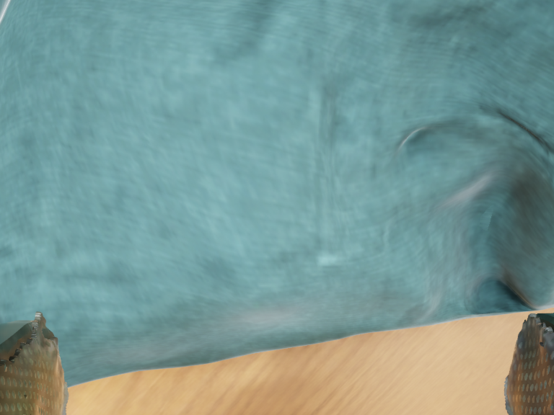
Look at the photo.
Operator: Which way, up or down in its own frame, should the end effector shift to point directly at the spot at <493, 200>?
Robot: down
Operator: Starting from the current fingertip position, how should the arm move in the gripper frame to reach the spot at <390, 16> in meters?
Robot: 0.020 m to the right, 0.039 m up, 0.048 m forward
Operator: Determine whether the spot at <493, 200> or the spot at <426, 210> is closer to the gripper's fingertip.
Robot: the spot at <426, 210>
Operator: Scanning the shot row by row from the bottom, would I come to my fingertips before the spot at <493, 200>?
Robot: yes
